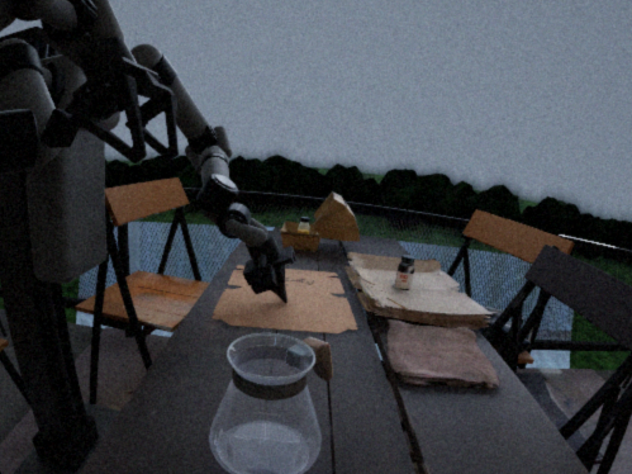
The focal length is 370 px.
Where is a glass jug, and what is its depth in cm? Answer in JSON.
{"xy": [246, 427], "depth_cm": 32.3}
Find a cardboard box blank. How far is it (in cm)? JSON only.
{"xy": [318, 314], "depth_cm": 73.3}
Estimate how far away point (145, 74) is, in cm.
33.2
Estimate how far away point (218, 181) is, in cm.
65.3
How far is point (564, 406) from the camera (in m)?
1.454
